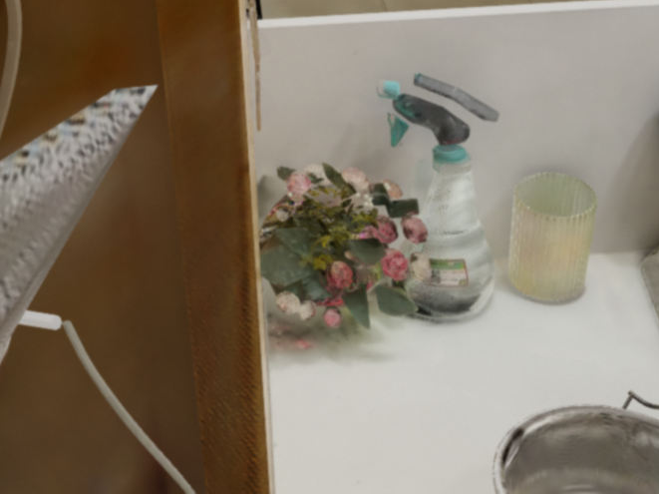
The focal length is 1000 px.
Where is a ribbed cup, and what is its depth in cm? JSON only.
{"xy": [538, 247], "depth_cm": 82.1}
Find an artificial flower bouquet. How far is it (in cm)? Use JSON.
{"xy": [348, 263], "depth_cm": 80.1}
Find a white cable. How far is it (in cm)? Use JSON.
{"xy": [185, 485], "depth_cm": 45.8}
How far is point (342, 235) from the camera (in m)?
0.760
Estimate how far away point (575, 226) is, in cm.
80.6
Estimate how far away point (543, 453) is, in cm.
57.7
